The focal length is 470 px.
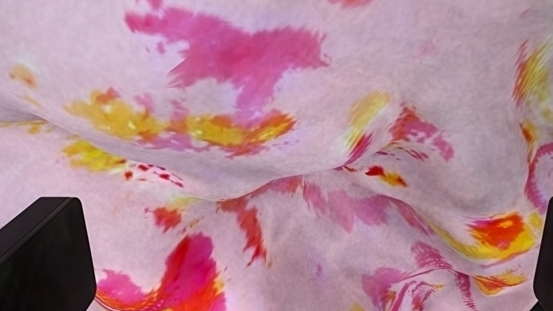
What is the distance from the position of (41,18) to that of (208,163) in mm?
50

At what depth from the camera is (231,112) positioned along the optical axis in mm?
105

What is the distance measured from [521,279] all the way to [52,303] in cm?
20.2

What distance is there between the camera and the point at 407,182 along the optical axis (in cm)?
17.7

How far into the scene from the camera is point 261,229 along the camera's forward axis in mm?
183

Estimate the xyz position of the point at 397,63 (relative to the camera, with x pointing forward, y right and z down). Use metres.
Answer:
(0.119, 0.031, -0.024)

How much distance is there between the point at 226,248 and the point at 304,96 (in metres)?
0.084

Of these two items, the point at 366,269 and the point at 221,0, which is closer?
the point at 221,0

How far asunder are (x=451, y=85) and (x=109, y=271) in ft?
0.415

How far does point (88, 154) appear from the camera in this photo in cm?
15.3

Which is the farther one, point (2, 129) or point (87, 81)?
point (2, 129)

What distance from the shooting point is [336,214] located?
201 mm

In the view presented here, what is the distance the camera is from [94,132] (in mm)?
106

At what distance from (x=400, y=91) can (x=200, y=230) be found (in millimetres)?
90

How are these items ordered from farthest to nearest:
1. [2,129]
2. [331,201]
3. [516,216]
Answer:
[331,201], [516,216], [2,129]

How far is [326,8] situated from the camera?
9.6 cm

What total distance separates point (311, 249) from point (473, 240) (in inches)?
2.52

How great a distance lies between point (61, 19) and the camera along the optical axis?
9.1 centimetres

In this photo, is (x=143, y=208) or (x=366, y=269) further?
(x=366, y=269)

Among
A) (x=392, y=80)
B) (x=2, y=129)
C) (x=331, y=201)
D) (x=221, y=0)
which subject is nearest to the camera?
(x=221, y=0)

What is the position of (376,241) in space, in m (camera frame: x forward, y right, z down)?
(0.212, 0.045, 0.039)

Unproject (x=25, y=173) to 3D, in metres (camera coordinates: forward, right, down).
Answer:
(0.156, -0.081, 0.006)

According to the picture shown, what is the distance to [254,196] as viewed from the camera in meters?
0.182
